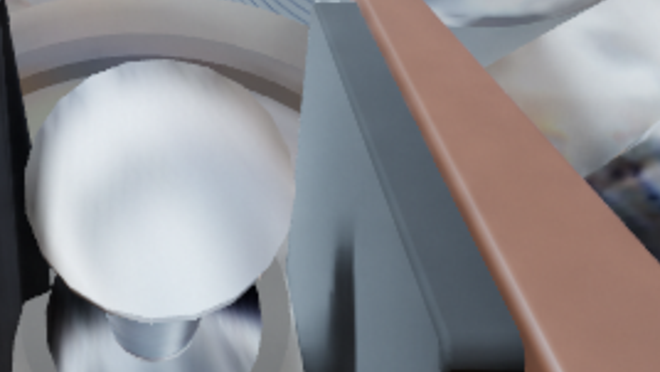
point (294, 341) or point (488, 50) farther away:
point (294, 341)
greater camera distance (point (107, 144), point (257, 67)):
point (257, 67)
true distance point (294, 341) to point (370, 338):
0.123 m
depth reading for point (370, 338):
0.045 m
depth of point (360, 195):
0.047 m
